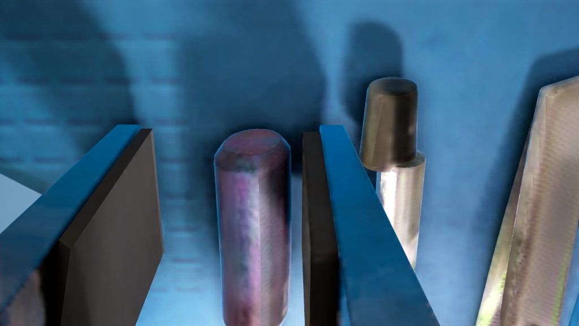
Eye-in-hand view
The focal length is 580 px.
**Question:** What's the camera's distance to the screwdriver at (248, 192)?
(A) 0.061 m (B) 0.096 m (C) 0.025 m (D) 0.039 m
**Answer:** (B) 0.096 m

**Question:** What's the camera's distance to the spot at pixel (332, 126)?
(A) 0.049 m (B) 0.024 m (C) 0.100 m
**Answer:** (C) 0.100 m

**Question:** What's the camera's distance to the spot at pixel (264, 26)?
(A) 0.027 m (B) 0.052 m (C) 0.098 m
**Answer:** (C) 0.098 m

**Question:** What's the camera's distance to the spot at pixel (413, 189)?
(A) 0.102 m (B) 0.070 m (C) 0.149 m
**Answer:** (A) 0.102 m

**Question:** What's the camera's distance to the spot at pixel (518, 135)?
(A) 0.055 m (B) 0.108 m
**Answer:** (B) 0.108 m

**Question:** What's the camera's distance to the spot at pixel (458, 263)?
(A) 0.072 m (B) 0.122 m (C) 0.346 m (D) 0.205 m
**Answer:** (B) 0.122 m

